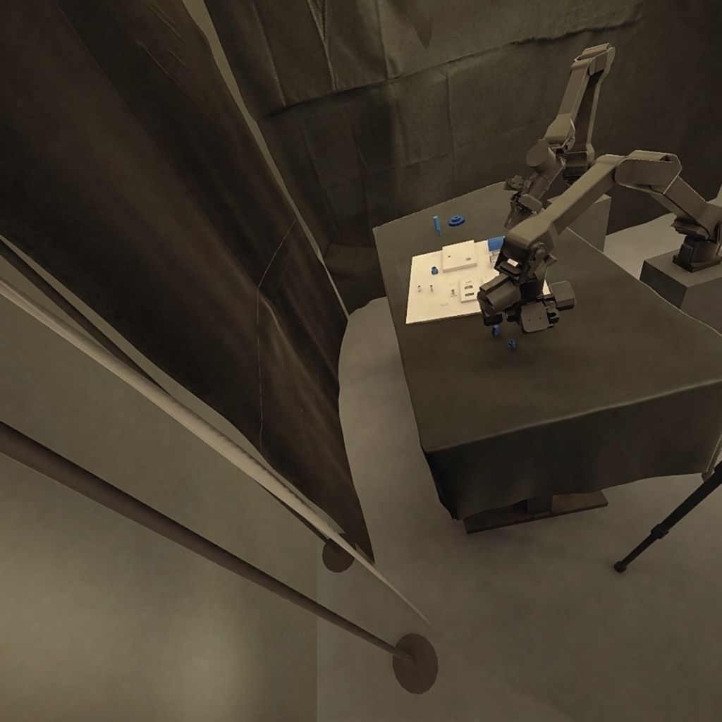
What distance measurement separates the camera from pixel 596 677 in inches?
35.93

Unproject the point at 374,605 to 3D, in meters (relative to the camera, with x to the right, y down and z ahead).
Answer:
(0.045, 0.848, 1.193)

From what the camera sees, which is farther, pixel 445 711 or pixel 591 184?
pixel 445 711

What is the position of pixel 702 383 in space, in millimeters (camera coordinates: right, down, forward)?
(615, 41, 619)

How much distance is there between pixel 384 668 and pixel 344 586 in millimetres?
268

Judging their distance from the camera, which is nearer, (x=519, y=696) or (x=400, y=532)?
(x=519, y=696)

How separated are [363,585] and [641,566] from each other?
34.79 inches

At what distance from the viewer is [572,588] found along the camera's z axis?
105.3cm

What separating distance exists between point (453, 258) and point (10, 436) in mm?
1135

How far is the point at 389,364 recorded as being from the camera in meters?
2.012

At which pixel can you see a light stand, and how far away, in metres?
(670,519), 0.828 metres

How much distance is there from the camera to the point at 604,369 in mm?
701

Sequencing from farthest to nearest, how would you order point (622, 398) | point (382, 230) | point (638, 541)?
point (382, 230) > point (638, 541) > point (622, 398)

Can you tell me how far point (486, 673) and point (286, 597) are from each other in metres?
0.879

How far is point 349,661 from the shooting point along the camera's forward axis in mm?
1107

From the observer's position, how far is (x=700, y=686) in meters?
0.847

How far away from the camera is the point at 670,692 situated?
85.6 centimetres

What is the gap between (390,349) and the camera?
82.72 inches
